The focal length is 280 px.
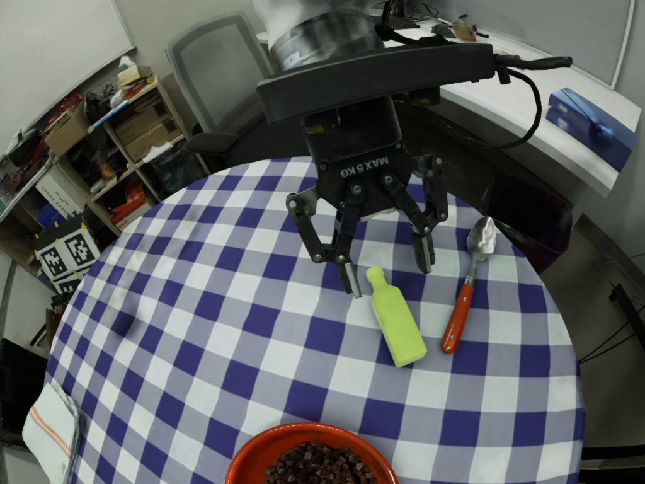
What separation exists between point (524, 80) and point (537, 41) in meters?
1.178

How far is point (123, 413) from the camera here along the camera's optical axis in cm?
29.1

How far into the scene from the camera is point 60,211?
41.08 inches

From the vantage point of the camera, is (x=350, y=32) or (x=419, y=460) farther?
(x=419, y=460)

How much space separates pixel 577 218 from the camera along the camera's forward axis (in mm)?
837

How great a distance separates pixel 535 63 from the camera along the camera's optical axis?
0.319ft

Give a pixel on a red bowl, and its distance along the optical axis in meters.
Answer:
(279, 440), 0.229 meters

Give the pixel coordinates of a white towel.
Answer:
(60,423)

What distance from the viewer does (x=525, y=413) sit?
0.702 ft

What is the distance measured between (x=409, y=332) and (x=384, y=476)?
147 millimetres

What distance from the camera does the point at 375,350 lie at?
0.301 metres

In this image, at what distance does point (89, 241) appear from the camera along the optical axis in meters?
1.157

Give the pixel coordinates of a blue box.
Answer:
(603,138)

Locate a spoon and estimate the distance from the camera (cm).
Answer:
(482, 239), 34.4 cm

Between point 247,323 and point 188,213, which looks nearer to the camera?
point 247,323

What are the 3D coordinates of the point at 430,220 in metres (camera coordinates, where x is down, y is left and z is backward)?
(-0.019, -0.094, -0.234)

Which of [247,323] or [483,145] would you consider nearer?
[483,145]

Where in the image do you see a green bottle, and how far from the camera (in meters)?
(402, 328), 0.277 meters

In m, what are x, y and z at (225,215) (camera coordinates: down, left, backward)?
(-0.047, 0.171, -0.480)

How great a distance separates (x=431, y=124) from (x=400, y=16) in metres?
0.760

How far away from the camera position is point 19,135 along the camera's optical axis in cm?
80.6

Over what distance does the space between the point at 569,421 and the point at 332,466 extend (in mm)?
274
